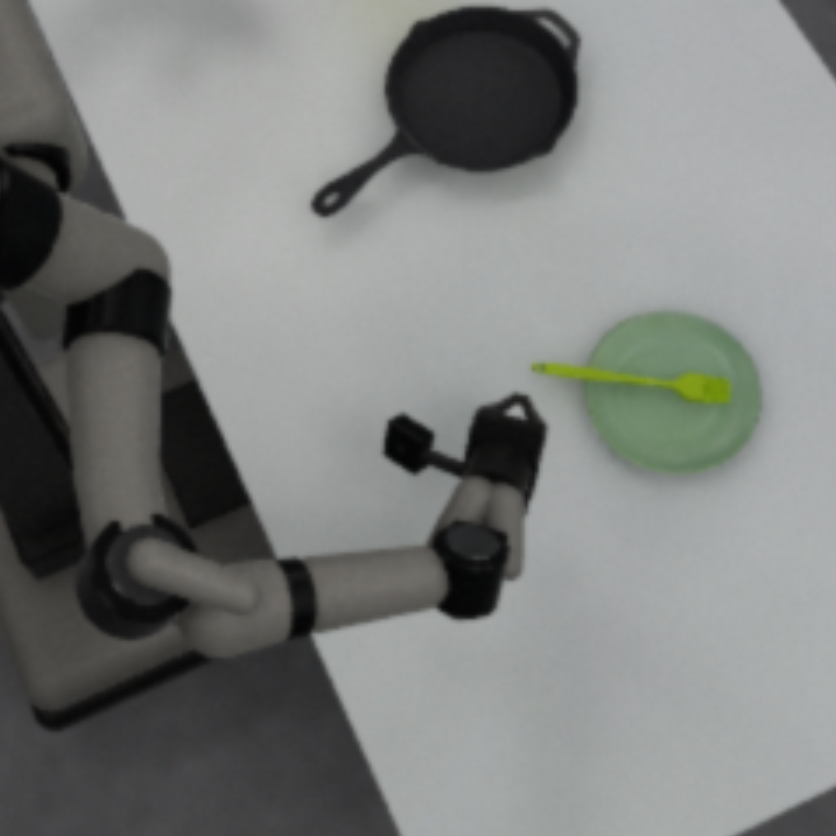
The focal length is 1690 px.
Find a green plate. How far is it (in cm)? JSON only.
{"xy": [634, 421], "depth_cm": 175.6}
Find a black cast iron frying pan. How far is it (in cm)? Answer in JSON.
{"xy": [508, 110], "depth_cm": 193.2}
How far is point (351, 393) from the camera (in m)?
1.797
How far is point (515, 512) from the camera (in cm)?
148.7
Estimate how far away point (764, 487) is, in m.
1.719
